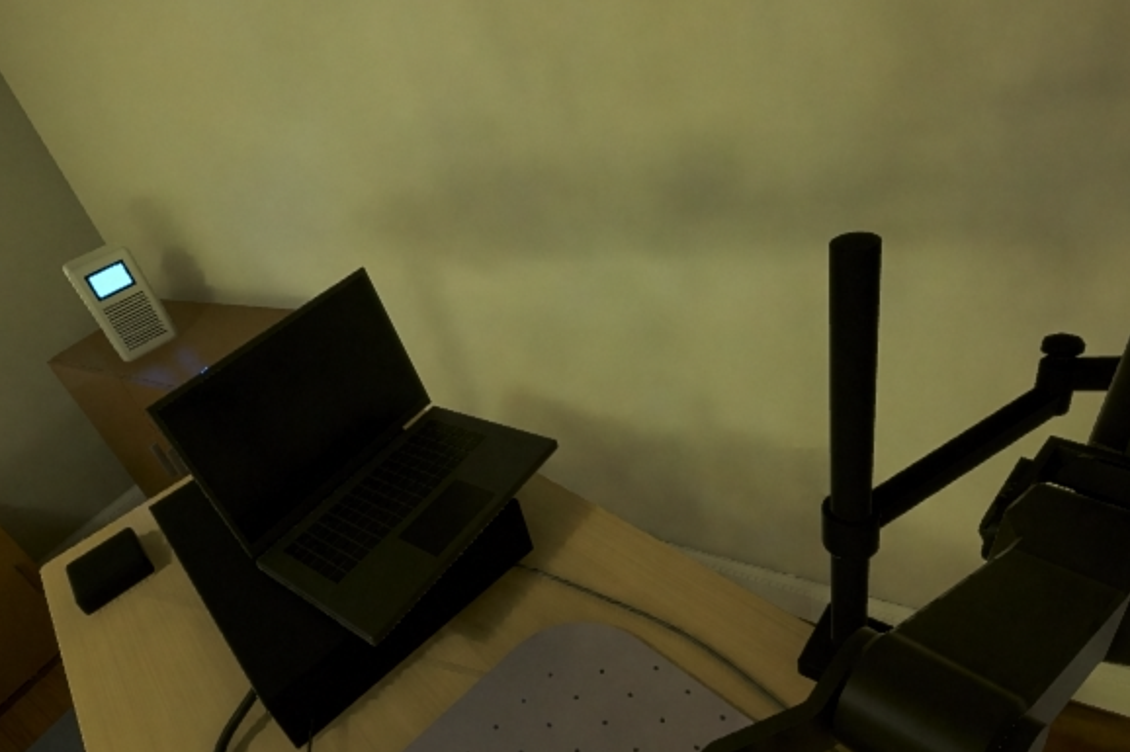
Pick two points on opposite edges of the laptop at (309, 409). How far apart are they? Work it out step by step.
Actual size ≈ 33.7 cm
Opposite edges: (197, 484), (404, 346)
Apparent size = √((404 − 197)² + (484 − 346)²) = 249 px
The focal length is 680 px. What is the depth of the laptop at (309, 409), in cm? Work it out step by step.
Distance = focal length × actual size ÷ apparent size = 680 × 33.7 ÷ 249 = 92.0 cm
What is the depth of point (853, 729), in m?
0.204
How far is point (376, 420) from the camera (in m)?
0.954
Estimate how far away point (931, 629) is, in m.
0.222
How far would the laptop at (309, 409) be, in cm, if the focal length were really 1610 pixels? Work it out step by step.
Distance = focal length × actual size ÷ apparent size = 1610 × 33.7 ÷ 249 = 217.9 cm
